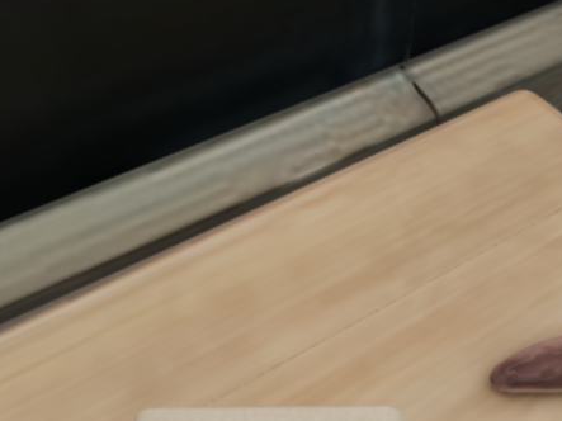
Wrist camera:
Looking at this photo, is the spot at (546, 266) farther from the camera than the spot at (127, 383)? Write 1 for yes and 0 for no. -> 1
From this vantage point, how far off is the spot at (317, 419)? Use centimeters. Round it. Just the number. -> 13
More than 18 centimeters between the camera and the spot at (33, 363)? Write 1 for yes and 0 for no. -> 1
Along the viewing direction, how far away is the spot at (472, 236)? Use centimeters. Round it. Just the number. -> 49
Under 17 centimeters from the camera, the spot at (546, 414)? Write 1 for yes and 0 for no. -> 0
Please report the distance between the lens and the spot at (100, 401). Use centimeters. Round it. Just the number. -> 39
